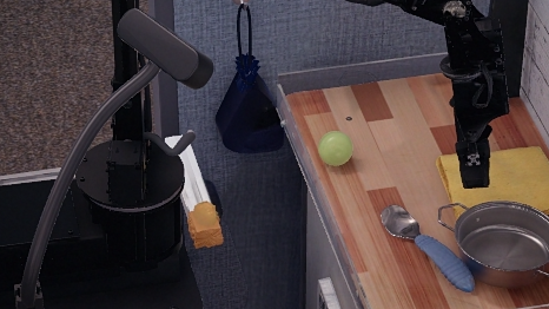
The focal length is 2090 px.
From the dark drawstring bag at x=255, y=120, how far is the silver metal pot at x=498, y=241? Use a full sentence.
Answer:
The Euclidean distance from the dark drawstring bag at x=255, y=120 to the silver metal pot at x=498, y=241 measures 1.0ft.
How far does the dark drawstring bag at x=255, y=120 lie from the point of view of this shot? Use a full sentence.
Answer:
The distance between the camera and the dark drawstring bag at x=255, y=120 comes out to 7.2ft.
What is the distance between the camera and the green fruit at x=333, y=153? Use a full sentence.
Answer:
From the lens, the green fruit at x=333, y=153 is about 6.8ft away.
